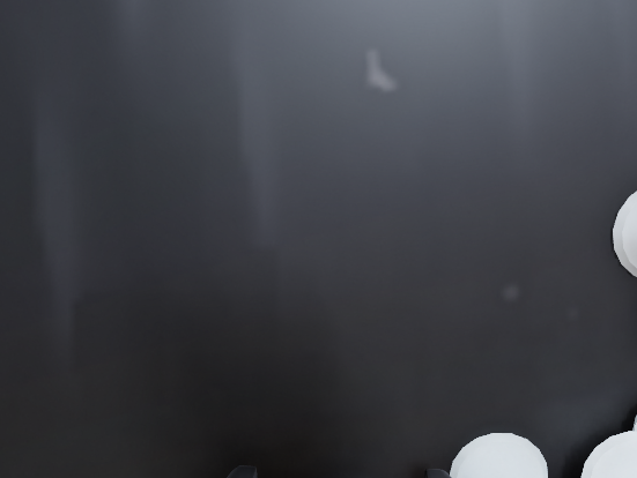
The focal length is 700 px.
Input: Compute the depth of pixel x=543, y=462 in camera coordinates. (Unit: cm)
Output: I'd estimate 11.2 cm.
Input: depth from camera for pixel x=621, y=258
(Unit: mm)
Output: It's about 104 mm away.
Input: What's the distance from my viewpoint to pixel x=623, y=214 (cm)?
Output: Looks like 10.3 cm.
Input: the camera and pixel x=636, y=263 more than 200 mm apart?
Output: no
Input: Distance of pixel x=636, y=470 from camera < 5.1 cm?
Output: no
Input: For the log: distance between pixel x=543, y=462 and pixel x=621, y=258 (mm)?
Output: approx 35 mm
